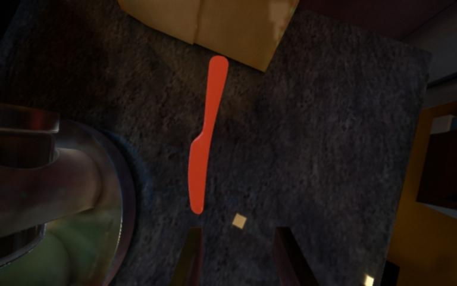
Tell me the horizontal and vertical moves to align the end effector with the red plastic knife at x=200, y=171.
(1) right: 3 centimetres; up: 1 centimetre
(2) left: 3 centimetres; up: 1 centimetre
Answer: 2
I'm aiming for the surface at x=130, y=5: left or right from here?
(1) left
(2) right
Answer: 1
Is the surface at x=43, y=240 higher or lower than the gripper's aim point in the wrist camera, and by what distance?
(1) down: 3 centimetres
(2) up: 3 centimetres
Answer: 1
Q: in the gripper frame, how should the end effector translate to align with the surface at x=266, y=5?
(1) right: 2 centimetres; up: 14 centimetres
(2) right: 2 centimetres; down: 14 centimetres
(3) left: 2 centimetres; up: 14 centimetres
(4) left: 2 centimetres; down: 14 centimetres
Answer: 1
